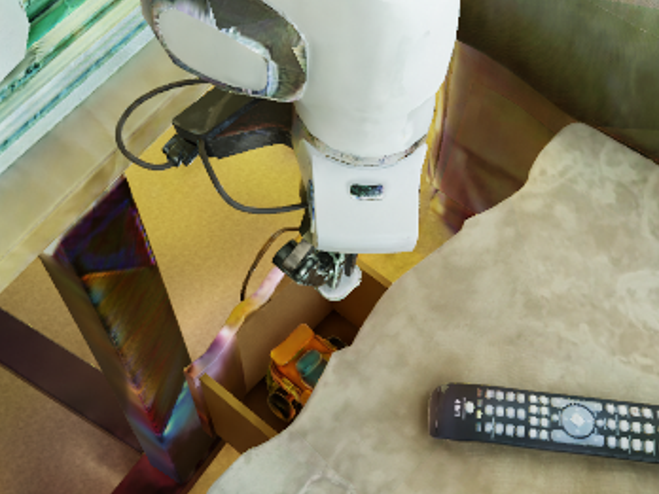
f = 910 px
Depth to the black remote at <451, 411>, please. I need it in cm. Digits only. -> 69.9
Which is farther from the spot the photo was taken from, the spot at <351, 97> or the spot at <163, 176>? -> spot at <163, 176>
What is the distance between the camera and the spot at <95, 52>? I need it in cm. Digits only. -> 69.3
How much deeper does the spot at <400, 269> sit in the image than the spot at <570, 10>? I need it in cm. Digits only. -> 63.8
